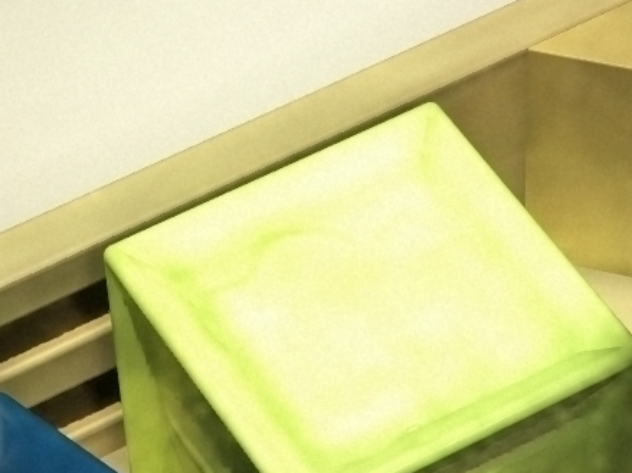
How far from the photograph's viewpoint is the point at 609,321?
46.4 cm

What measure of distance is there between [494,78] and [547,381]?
0.209ft

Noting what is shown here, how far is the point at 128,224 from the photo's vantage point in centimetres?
48.5

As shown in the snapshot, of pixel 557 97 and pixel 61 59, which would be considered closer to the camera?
pixel 557 97

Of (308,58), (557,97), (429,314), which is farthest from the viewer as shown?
(308,58)

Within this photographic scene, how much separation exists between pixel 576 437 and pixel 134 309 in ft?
0.21

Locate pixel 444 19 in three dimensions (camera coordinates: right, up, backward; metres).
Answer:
(0.021, 0.036, -0.582)

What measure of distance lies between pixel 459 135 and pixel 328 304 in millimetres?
34

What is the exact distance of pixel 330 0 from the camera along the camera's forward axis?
0.58 metres

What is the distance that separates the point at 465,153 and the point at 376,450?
5.1cm

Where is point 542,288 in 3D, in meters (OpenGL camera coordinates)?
(0.031, -0.007, -0.471)

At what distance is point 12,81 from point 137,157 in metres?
0.03

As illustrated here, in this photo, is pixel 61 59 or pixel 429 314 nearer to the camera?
pixel 429 314

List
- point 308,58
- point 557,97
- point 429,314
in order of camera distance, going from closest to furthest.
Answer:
point 429,314, point 557,97, point 308,58

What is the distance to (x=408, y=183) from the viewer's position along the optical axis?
19.09 inches

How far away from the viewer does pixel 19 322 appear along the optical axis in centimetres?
49.8

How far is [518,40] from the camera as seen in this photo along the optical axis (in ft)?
1.66

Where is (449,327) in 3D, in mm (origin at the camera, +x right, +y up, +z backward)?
(18, -12, -467)

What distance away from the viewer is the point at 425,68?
1.647 ft

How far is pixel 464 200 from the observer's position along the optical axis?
48.1cm

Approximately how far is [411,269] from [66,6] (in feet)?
0.43

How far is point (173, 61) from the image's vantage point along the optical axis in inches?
22.74

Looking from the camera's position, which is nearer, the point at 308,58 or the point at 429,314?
the point at 429,314
